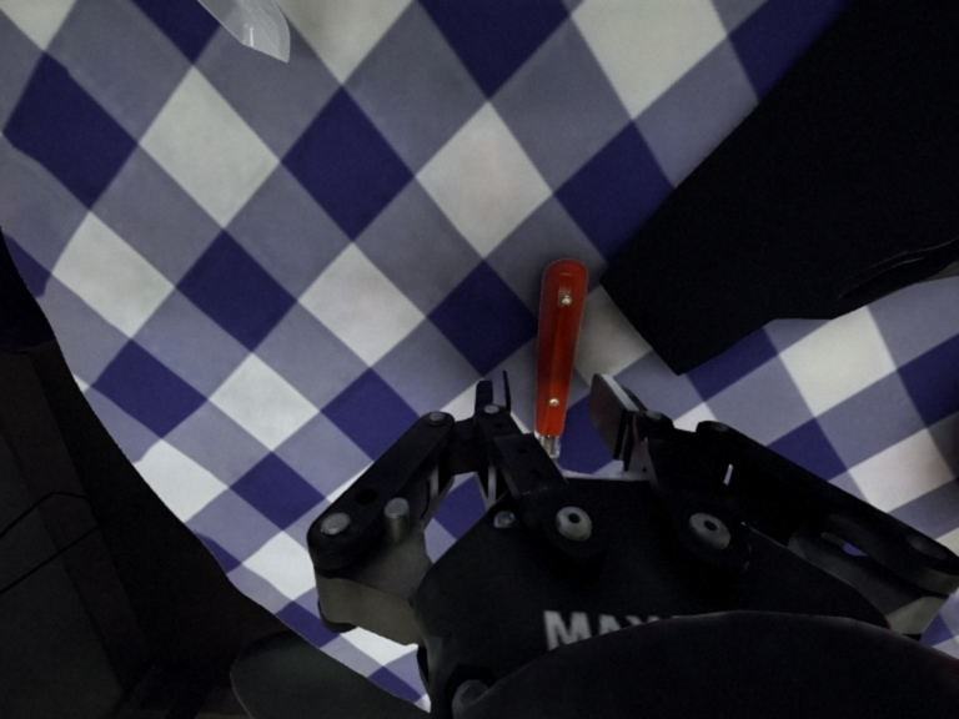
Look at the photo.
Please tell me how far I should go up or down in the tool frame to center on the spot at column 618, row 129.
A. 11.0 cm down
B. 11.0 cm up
B. 11.0 cm up
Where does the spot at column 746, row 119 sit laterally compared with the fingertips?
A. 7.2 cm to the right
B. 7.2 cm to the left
A. 7.2 cm to the right
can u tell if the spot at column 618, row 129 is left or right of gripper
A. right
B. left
A. right
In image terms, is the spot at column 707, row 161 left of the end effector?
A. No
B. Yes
A. No
